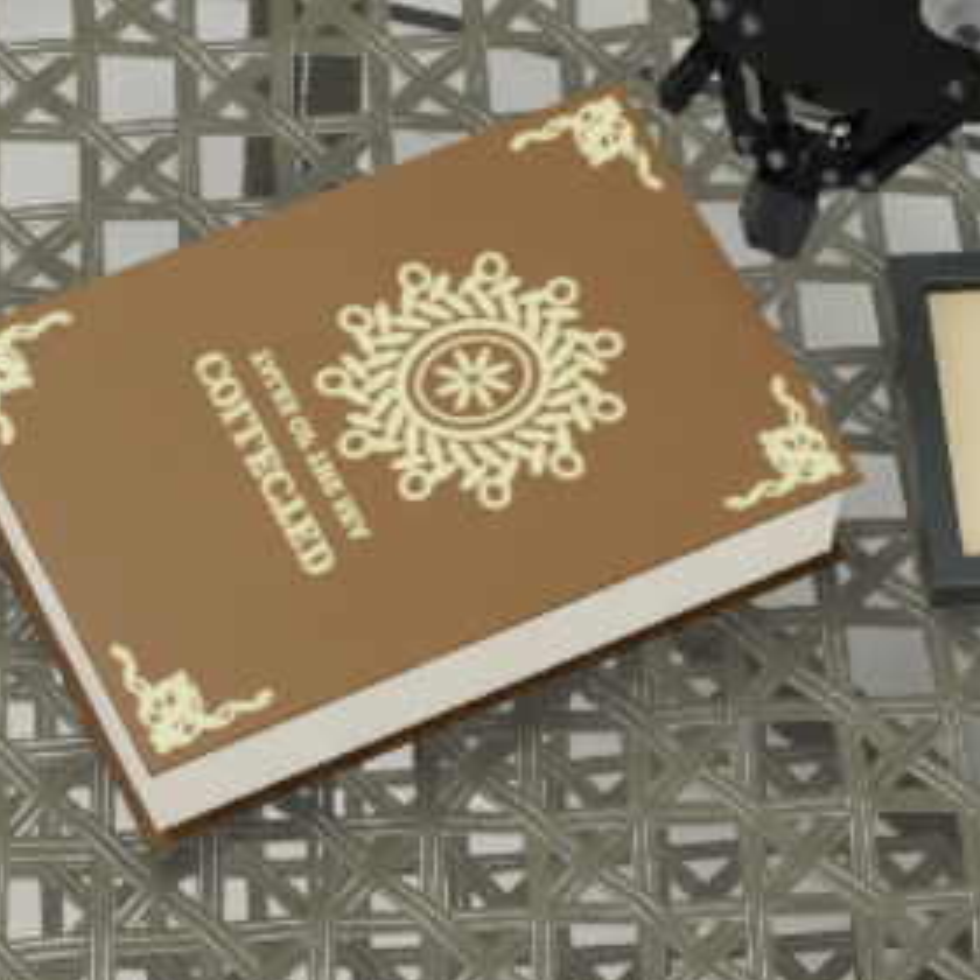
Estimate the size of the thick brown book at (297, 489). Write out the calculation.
Real size: about 22.1 cm
Edges: (24, 604), (752, 298)
Apparent size = sqrt((752 - 24)^2 + (604 - 298)^2) = 790 px
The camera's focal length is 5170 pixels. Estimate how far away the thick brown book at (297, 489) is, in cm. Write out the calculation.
Distance = focal length * real size / apparent size = 5170 * 22.1 / 790 = 144.6 cm
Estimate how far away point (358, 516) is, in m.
1.413
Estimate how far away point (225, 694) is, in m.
1.378
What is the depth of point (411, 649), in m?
1.390
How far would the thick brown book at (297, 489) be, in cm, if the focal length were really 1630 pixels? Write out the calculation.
Distance = focal length * real size / apparent size = 1630 * 22.1 / 790 = 45.6 cm
